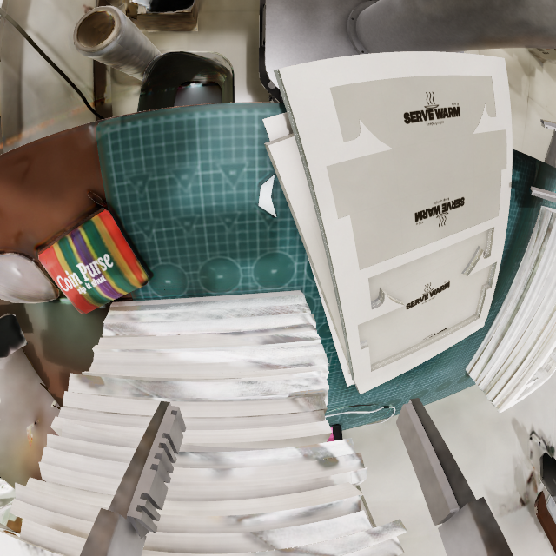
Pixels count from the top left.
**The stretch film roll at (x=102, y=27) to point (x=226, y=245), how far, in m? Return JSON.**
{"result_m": 0.550}

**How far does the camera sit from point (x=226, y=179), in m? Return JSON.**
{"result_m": 0.231}

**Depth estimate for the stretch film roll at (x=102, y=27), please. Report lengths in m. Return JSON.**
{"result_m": 0.299}

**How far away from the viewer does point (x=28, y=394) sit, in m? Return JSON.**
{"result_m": 0.285}

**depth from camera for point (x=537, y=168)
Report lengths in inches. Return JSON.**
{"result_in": 10.7}

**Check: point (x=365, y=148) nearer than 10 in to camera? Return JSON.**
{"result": true}

